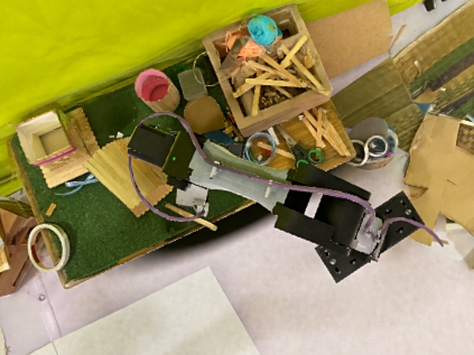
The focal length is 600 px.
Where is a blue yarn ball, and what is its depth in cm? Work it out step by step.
Location: (268, 27)
Endpoints: (252, 18), (275, 41)
Span in pixels = sqrt((275 - 252)^2 + (41 - 18)^2) = 33 px
True span ≈ 6.2 cm
Depth = focal length * true span / span in pixels = 600 * 6.2 / 33 = 112.7 cm
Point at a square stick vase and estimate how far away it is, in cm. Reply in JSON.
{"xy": [57, 143], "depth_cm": 117.3}
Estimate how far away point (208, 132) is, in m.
1.20
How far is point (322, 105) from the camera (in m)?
1.23
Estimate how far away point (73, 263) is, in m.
1.15
